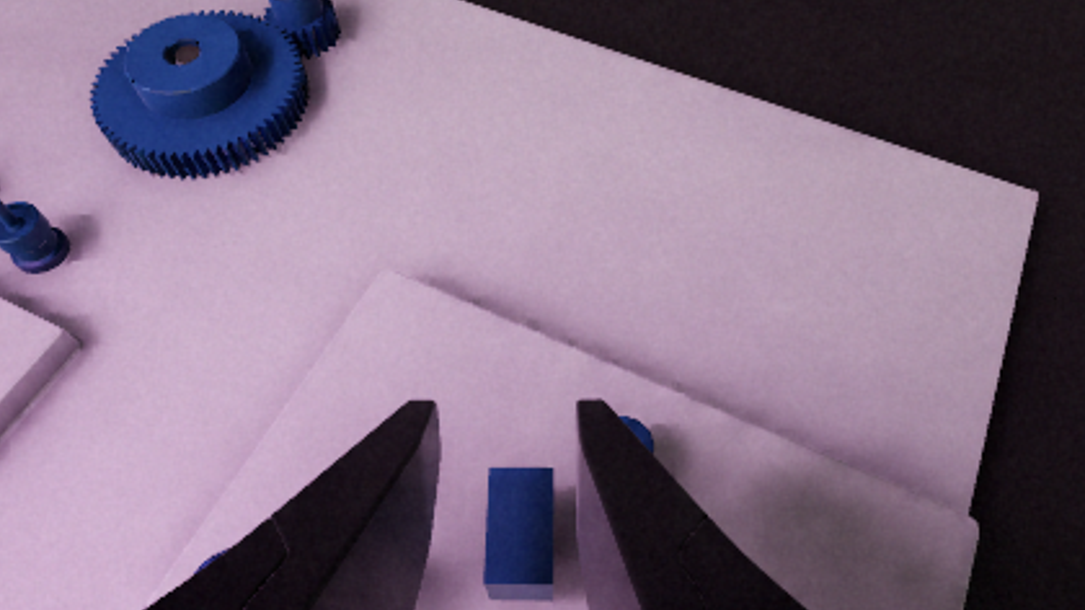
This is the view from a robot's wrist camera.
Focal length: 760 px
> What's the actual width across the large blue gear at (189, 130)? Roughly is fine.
6 cm
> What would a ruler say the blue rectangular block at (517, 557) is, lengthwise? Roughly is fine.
2 cm
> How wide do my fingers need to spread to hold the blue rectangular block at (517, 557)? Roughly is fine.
1 cm
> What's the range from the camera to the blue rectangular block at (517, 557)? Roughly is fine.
13 cm
